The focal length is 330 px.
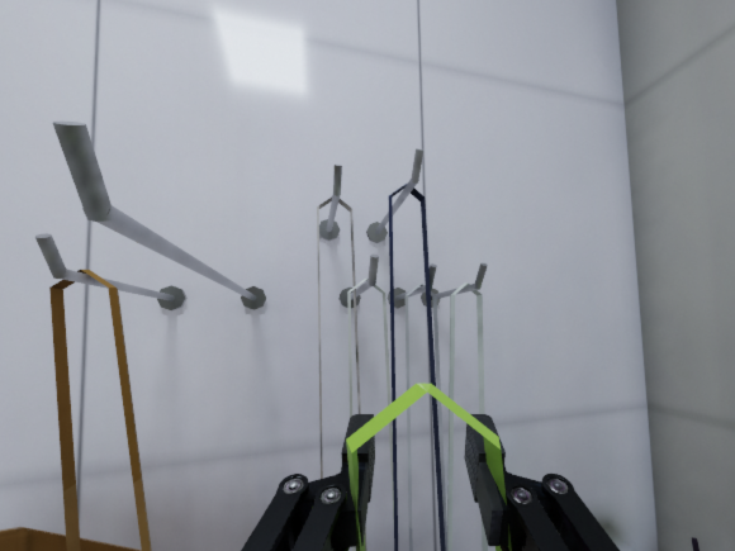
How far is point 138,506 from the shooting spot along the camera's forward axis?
10.20 inches

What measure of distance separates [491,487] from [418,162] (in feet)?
0.95

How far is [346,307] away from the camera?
483 mm

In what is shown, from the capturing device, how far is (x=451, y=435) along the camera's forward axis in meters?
0.36

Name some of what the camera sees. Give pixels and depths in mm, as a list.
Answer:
- navy blue bag (427, 290): 343 mm

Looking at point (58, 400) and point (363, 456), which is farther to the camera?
point (58, 400)

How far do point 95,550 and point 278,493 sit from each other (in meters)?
0.39

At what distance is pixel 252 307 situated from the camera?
18.28 inches

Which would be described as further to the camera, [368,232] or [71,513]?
[368,232]

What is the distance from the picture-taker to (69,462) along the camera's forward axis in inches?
10.39

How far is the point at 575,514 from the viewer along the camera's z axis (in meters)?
0.07

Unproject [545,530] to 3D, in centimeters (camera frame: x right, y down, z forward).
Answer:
(4.0, 5.6, 6.3)

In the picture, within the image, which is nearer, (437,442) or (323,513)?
(323,513)

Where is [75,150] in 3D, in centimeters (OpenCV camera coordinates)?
(-8.8, -3.7, 12.0)

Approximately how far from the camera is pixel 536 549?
60mm

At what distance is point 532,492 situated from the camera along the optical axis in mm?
72

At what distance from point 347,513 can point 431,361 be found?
267 millimetres

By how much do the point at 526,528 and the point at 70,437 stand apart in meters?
0.34
